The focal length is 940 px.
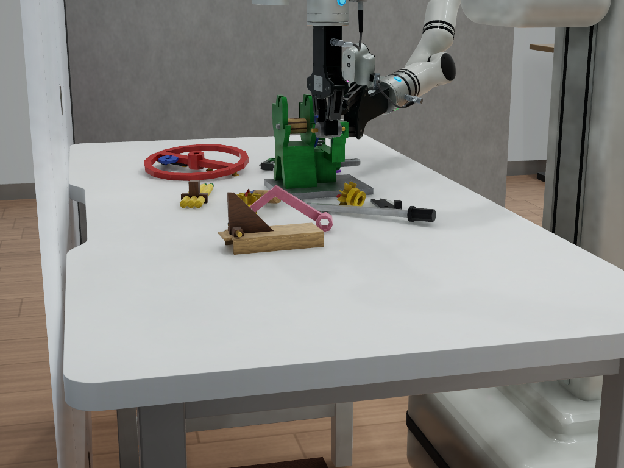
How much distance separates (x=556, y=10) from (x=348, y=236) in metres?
0.516

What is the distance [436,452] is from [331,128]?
2.412ft

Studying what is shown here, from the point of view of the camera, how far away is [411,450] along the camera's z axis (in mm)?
1883

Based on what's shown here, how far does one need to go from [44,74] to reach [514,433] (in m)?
0.982

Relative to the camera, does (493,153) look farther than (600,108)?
Yes

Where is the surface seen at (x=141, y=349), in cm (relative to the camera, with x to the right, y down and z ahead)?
(-15.0, 10.1, 82.6)

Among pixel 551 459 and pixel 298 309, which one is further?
pixel 551 459

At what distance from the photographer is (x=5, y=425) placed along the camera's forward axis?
2315mm

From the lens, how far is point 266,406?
0.854 metres

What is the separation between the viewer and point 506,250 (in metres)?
1.130

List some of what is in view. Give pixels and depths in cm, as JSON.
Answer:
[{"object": "sheaf", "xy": [194, 198], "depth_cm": 135.4}, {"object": "flywheel", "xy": [193, 156], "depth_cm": 158.6}, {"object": "pinion", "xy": [358, 196], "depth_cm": 132.2}, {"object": "lever", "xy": [256, 205], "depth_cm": 121.7}, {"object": "shaft", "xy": [410, 212], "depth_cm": 125.0}, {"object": "trough", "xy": [251, 230], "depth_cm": 113.2}]

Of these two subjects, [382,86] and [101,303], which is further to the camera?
[382,86]

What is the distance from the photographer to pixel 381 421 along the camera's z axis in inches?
92.04

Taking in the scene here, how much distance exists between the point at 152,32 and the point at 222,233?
123.2 cm

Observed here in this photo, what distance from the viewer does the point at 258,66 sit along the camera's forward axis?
2.329m

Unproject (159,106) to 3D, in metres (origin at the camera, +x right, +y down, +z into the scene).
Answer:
(-0.369, -0.309, 2.284)

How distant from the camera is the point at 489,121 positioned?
254.7 cm

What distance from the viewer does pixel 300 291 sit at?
0.981 metres
